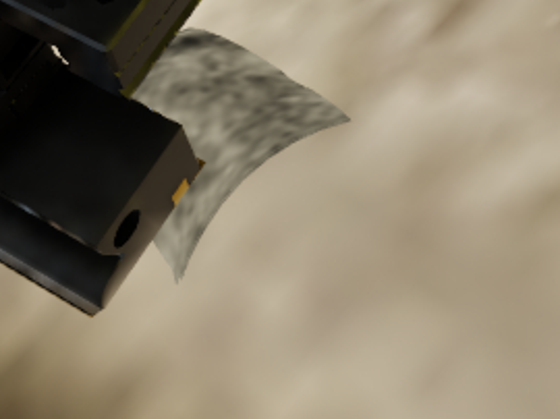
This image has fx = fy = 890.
Query: Camera distance of pixel column 71, row 229?
Result: 0.116 metres
Query: How far away from the viewer does pixel column 84, row 262 sit?
Result: 0.126 metres
Query: Distance of pixel column 46, row 239 from the lens?
Result: 0.128 metres
Query: Does the camera see pixel column 104, row 21 from a shorter distance than pixel column 30, row 137? Answer yes or no.
Result: Yes
Query: Please tell me the depth of pixel column 1, row 40 as seen from the camera.
Result: 0.114 metres
Query: Could you estimate how far pixel column 77, row 214 is from the camera?
Result: 0.117 metres
